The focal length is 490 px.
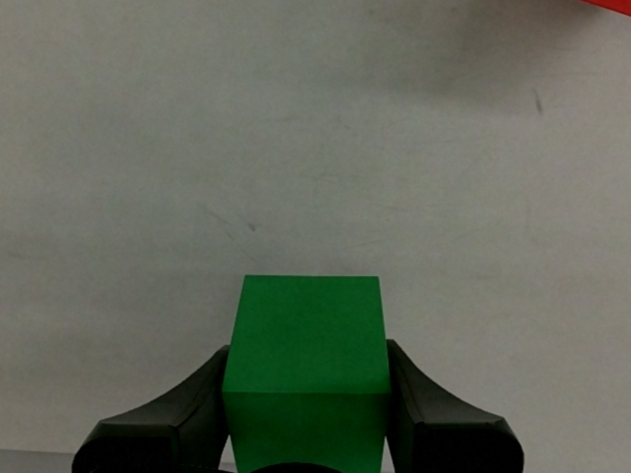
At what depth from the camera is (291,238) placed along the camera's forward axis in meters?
0.23

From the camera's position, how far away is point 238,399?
14.9 cm

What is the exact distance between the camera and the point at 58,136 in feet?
0.66

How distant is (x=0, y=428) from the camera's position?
339 mm

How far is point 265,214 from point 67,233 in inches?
3.72

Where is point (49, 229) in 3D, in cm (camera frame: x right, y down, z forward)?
(-12.4, -0.4, 23.1)

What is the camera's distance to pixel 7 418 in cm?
33.1

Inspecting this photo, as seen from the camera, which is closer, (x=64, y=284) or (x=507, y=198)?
(x=507, y=198)

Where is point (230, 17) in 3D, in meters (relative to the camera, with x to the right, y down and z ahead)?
(-0.030, -0.077, 0.169)

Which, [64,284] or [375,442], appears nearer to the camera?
[375,442]

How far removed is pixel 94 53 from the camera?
0.584 ft

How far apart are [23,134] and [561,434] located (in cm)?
35.4

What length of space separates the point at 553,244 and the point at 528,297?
0.04 metres

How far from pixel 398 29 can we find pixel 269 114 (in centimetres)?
5.8

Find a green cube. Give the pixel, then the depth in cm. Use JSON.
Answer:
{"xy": [278, 375], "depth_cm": 15.1}

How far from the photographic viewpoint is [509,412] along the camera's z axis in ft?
1.04

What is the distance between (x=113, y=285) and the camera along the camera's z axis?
25.3 centimetres

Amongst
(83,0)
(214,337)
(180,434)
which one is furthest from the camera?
(214,337)
